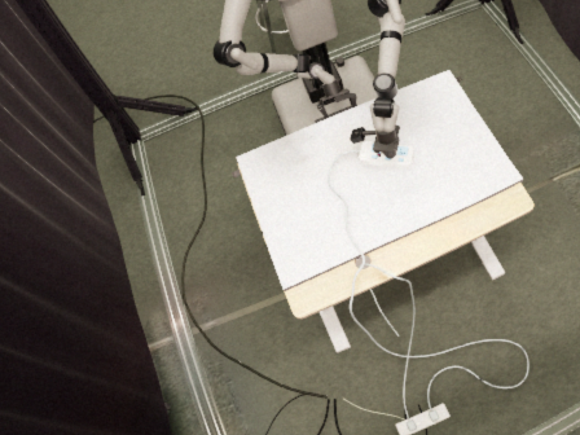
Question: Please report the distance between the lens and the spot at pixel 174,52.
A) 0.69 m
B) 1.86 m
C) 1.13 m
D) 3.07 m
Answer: D) 3.07 m

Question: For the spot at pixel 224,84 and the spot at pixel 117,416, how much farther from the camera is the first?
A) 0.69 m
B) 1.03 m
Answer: B) 1.03 m

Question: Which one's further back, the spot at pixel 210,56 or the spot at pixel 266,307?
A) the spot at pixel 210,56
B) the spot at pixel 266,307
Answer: A) the spot at pixel 210,56

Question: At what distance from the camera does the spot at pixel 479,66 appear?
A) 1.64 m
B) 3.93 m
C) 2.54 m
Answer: C) 2.54 m

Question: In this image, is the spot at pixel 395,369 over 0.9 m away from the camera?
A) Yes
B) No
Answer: A) Yes

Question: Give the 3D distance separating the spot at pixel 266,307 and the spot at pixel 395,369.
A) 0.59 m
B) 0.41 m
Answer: A) 0.59 m

